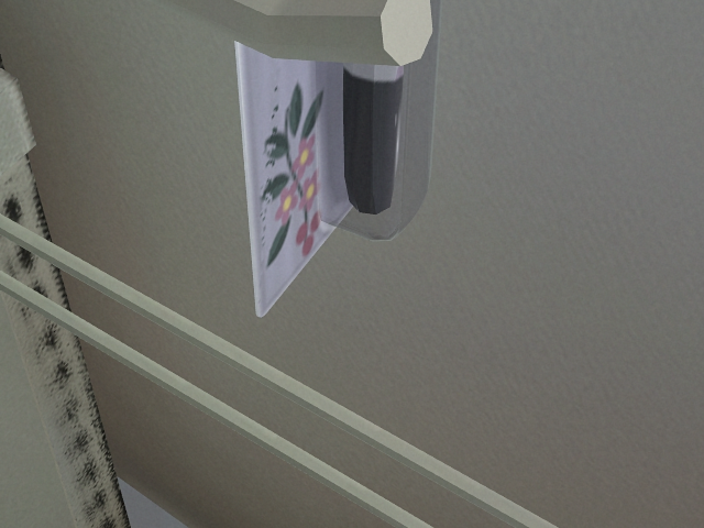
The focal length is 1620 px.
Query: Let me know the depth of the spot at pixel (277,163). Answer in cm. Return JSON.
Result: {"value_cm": 31.7}
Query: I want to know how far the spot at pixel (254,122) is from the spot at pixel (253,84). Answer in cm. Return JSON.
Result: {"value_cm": 1.0}
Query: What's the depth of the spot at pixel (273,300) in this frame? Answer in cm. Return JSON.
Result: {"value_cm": 34.8}
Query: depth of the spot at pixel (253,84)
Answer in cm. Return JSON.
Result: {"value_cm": 29.1}
